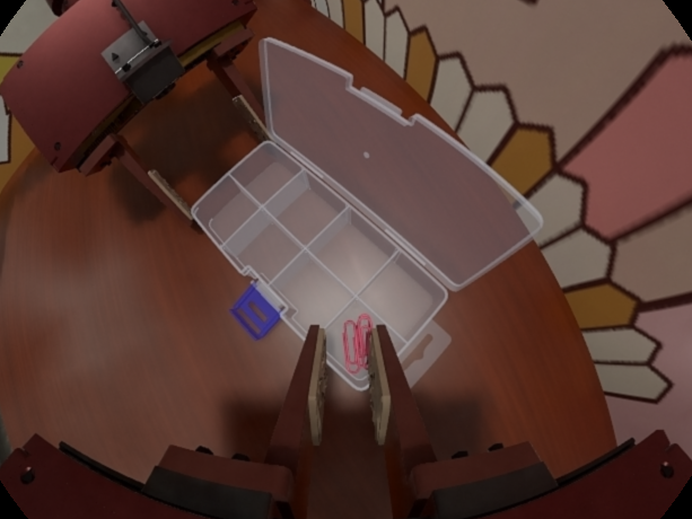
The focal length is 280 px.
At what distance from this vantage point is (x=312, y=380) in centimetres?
7.5

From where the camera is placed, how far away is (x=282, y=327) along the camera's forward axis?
0.149m

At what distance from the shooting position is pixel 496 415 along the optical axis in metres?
0.132

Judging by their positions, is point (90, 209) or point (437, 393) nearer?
point (437, 393)

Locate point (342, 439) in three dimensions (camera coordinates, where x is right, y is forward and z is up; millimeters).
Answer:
(-2, 132, -98)

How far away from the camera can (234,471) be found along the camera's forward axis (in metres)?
0.037

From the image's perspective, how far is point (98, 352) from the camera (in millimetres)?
143

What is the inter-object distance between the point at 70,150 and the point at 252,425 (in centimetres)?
17.9

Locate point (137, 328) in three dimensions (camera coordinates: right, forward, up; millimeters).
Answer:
(-139, 149, -46)

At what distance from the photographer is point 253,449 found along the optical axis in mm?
130

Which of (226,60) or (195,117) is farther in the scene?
(195,117)

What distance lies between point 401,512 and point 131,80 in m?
0.164

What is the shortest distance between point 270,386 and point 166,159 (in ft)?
0.602

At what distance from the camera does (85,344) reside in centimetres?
14.5

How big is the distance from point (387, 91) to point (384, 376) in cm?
20.2

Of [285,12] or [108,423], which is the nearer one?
[108,423]

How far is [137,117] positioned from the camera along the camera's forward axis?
19.9 cm
